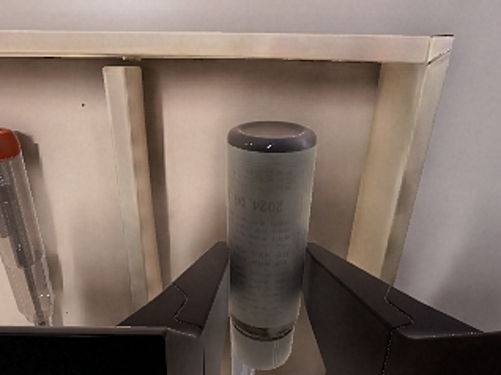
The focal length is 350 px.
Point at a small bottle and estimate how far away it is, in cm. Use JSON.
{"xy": [268, 300], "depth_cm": 9.9}
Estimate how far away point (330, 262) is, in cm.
9.0
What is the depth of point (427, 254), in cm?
14.6
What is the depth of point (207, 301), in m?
0.068
